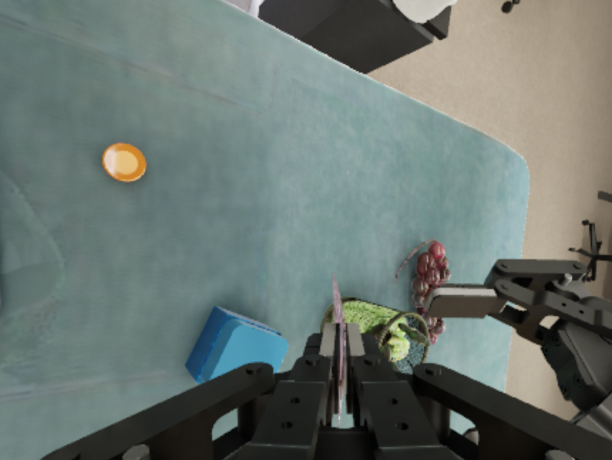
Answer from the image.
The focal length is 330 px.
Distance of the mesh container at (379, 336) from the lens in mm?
324mm
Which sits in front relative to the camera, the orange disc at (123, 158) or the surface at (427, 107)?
The orange disc at (123, 158)
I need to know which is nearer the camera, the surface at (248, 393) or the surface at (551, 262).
The surface at (248, 393)
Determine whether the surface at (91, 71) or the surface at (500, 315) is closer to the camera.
The surface at (500, 315)
